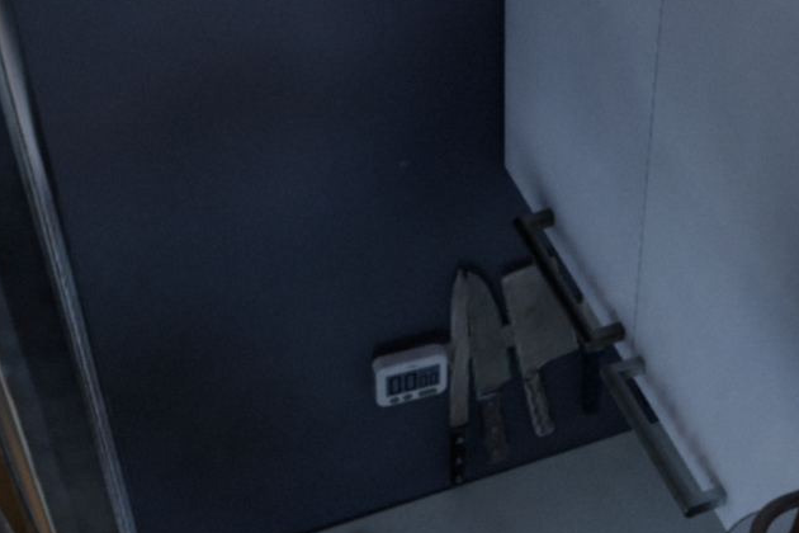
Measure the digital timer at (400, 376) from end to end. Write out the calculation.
Physical size ≈ 8.3 cm
Edge pixels: (372, 384), (447, 365)
Size in the image = √((447 − 372)² + (384 − 365)²) = 77 px
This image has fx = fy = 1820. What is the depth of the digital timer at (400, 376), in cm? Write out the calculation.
Distance from the camera = focal length × physical size ÷ size in the image = 1820 × 8.3 ÷ 77 = 196.2 cm
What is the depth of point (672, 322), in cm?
150.3
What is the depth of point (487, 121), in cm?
177.8
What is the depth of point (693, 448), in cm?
154.8
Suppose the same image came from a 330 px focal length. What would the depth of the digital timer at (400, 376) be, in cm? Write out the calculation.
Distance from the camera = focal length × physical size ÷ size in the image = 330 × 8.3 ÷ 77 = 35.6 cm
